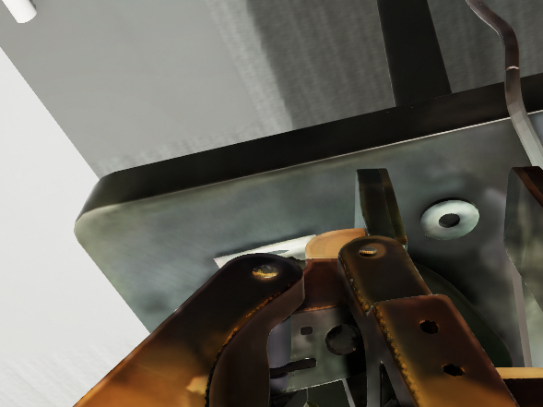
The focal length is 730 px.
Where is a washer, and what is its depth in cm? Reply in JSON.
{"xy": [442, 208], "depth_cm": 24.6}
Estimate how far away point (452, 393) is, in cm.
8.5
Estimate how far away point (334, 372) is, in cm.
12.5
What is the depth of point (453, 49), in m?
1.253
